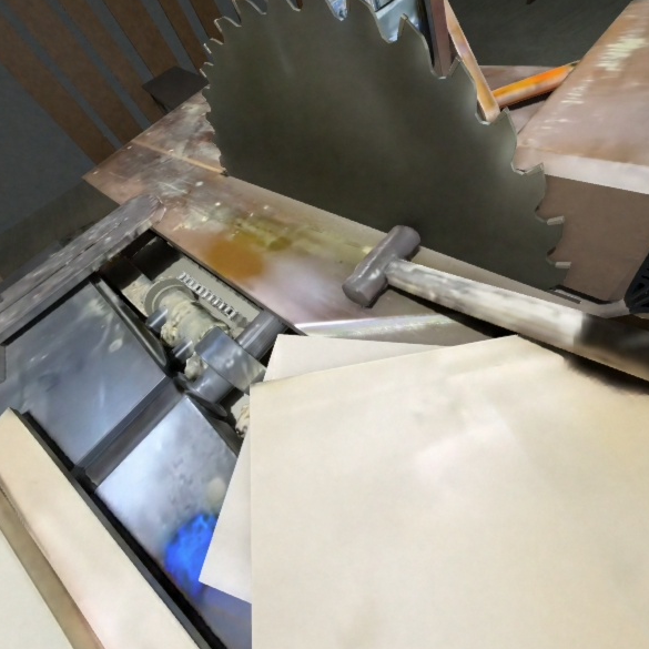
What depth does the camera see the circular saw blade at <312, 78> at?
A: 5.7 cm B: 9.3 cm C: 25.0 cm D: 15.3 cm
C

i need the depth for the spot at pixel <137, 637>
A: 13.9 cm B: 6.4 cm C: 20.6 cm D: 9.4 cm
C

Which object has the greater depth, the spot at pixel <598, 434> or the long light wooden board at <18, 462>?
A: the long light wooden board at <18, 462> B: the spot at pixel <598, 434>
A

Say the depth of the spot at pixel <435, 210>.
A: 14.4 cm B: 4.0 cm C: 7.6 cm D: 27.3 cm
D

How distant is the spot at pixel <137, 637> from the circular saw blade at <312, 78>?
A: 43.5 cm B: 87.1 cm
A

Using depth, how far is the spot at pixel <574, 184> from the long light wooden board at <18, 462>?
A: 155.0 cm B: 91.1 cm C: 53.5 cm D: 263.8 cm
C

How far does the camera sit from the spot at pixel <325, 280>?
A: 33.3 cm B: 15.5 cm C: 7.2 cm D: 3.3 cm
A

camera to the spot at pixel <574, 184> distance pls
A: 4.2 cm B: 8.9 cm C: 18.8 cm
C

